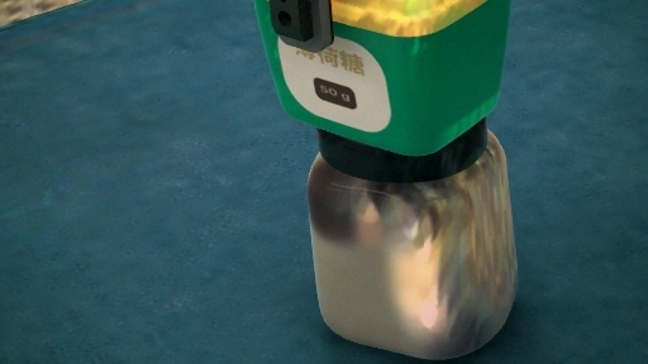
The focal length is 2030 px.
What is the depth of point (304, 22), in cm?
73.3
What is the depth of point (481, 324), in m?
0.812
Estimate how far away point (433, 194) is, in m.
0.784
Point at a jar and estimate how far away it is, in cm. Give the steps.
Location: (406, 263)
Edges: (314, 260), (514, 239)
Apparent size = √((514 − 314)² + (260 − 239)²) = 201 px
Actual size ≈ 8.3 cm
Distance from the camera = focal length × actual size ÷ apparent size = 2030 × 8.3 ÷ 201 = 83.8 cm
